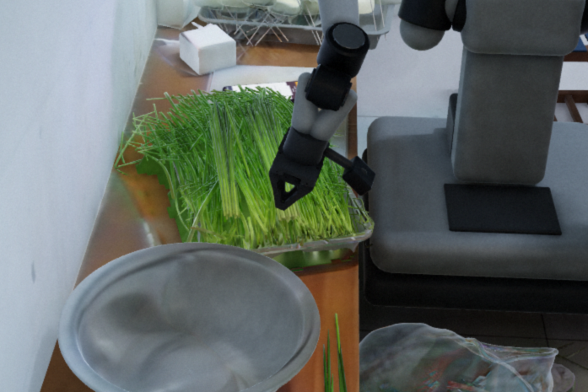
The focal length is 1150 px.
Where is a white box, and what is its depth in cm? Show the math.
Pixel: (207, 52)
Edge pixels: (179, 48), (236, 48)
Apparent size = 236 − 179 = 57 px
Real size ≈ 12.0 cm
Distance = focal length × real size ÷ apparent size = 1150 × 12.0 ÷ 57 = 242.1 cm
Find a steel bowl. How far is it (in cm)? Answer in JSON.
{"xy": [161, 313], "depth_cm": 165.9}
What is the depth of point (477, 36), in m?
1.949
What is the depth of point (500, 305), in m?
2.082
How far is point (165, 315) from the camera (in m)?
1.660
